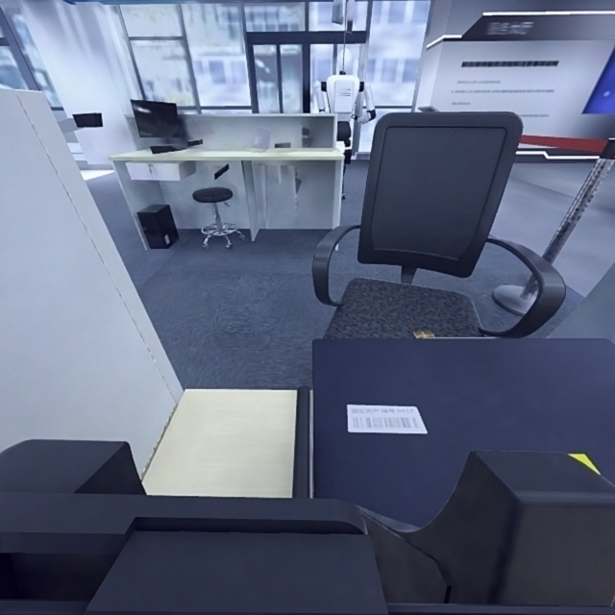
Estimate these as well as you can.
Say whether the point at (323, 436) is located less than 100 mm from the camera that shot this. no
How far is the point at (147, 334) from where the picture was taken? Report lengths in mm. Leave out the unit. 224
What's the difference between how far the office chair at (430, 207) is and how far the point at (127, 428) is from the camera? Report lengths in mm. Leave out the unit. 700
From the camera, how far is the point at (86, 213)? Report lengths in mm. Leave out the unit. 163
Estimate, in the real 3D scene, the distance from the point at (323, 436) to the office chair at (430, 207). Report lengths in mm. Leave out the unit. 917
